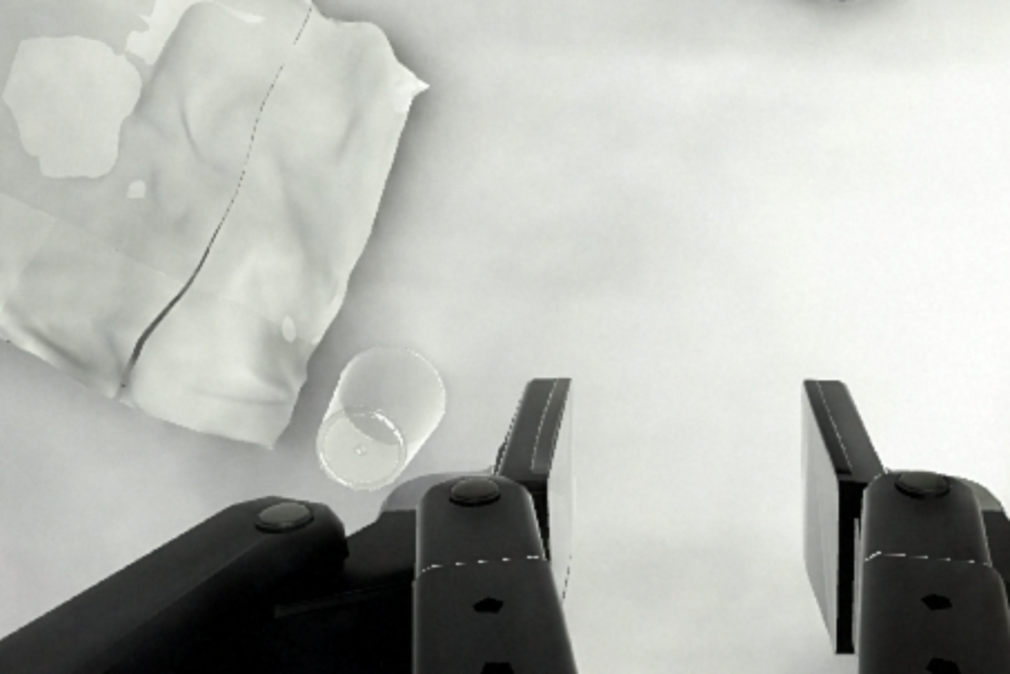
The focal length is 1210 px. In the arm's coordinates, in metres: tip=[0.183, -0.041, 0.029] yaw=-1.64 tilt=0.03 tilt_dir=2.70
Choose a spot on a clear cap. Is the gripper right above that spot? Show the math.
Clear cap: at (374, 412)
Spot straight below the gripper: (677, 228)
Gap right in the image ~ -0.069 m
Gap up in the image ~ -0.034 m
Image right, in the arm's axes = (cos(yaw), sin(yaw)) = (cos(-1.64), sin(-1.64)) = (-0.069, -0.998)
Image up, in the arm's axes = (-sin(yaw), cos(yaw)) = (0.998, -0.069)
Move = gap right * image right + gap up * image up = -0.069 * (-0.069, -0.998) + (-0.034) * (0.998, -0.069) = (-0.029, 0.071) m
Target = tip + move = (0.183, -0.041) + (-0.029, 0.071) = (0.154, 0.030) m
Distance to move = sqrt((-0.029)**2 + 0.071**2) = 0.077 m
Lined up (within 0.02 m)? 0.077 >= 0.02, so no
